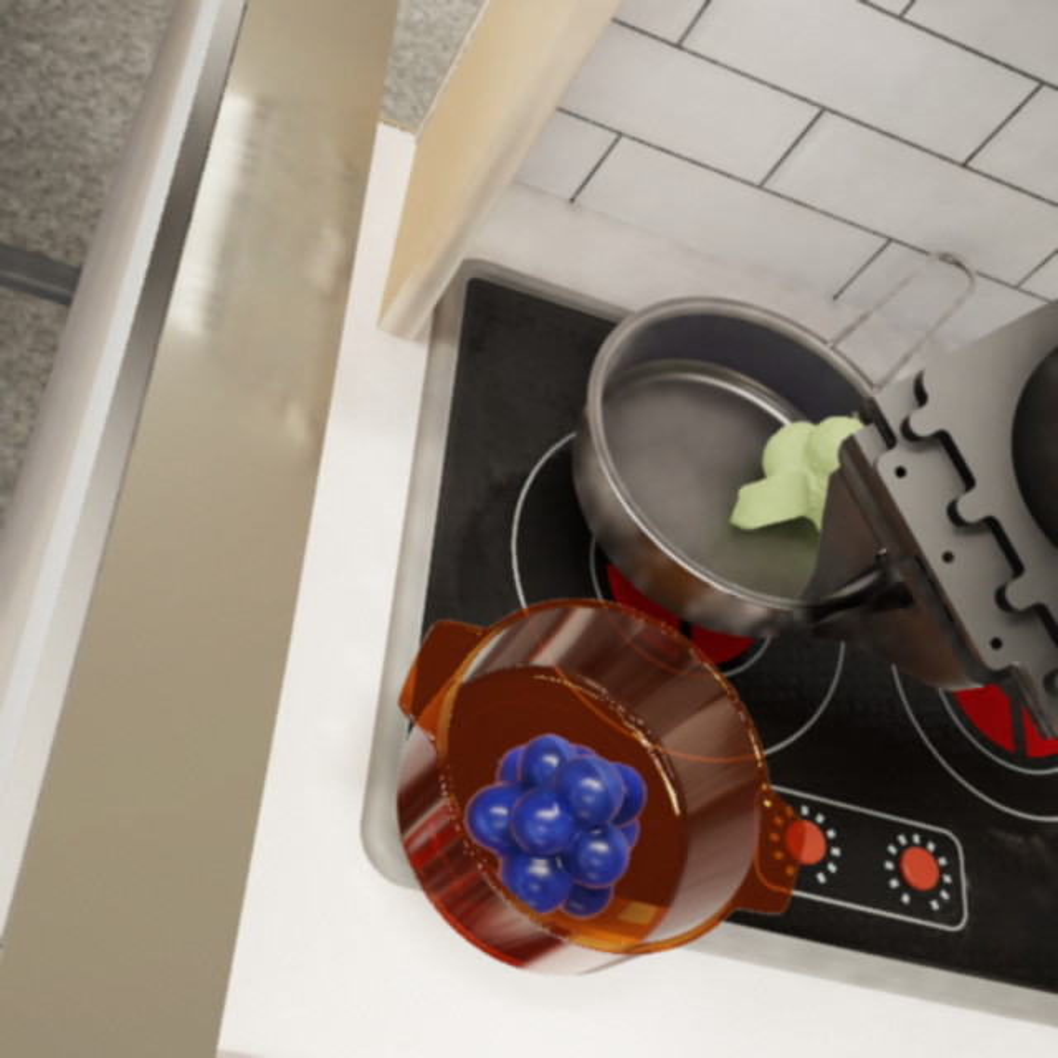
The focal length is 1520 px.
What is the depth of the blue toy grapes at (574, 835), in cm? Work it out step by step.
Physical size ≈ 4.0 cm
Endpoints: (476, 792), (628, 859)
Size in pixels = sqrt((628 - 476)^2 + (859 - 792)^2) = 166 px
Distance from the camera = focal length * physical size / size in pixels = 1520 * 4.0 / 166 = 36.6 cm
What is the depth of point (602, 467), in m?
0.375
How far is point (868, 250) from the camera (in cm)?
50.0
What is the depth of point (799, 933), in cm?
39.6
